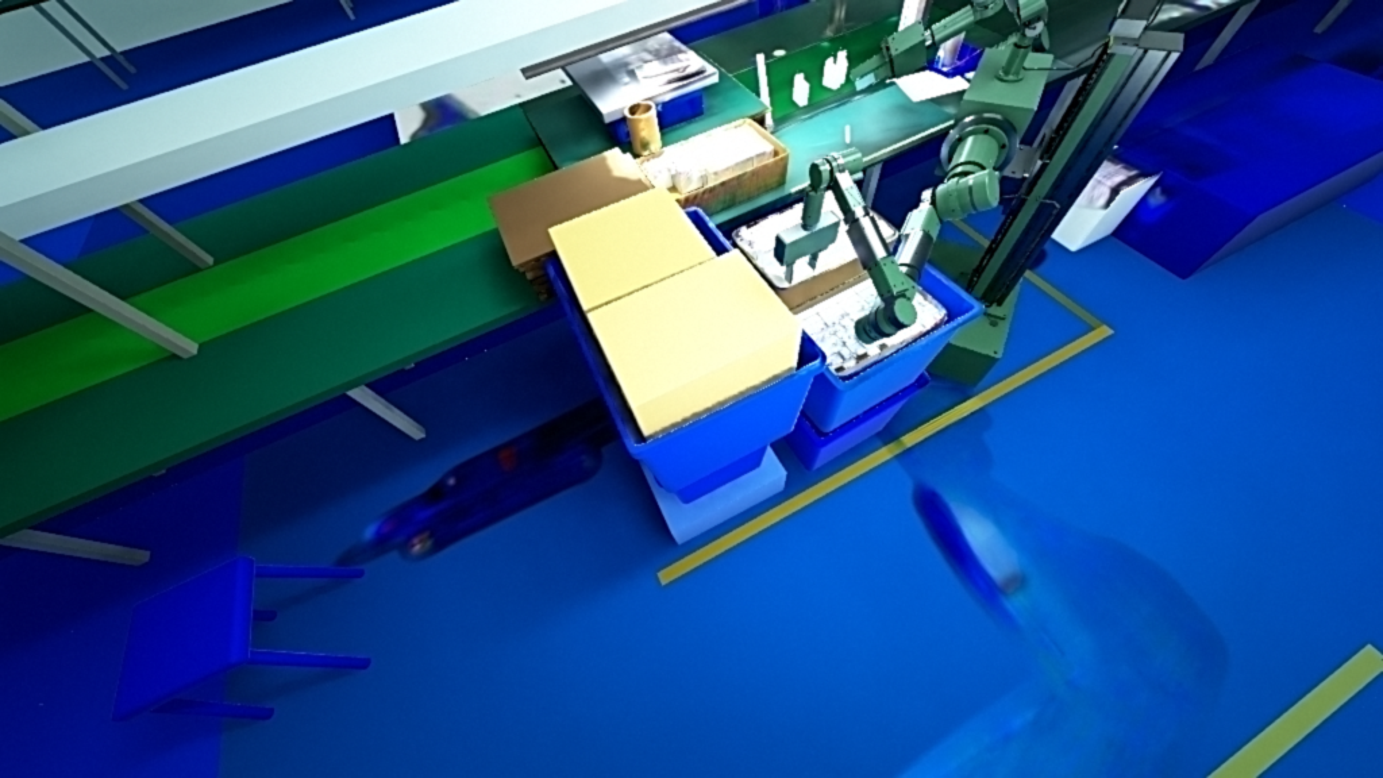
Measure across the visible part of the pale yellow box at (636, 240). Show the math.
Physical size ~ 29.1 cm
Opposite edges: (565, 272), (688, 218)
Size in the image = sqrt((688 - 565)**2 + (272 - 218)**2) = 134 px
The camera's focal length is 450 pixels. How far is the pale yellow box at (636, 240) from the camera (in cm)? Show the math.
Depth = focal length * physical size / size in the image = 450 * 29.1 / 134 = 97.7 cm
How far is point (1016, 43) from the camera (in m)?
1.075
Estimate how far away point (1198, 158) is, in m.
1.778
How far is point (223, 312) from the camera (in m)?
1.329
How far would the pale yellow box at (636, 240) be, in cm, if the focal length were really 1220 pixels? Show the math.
Depth = focal length * physical size / size in the image = 1220 * 29.1 / 134 = 264.9 cm
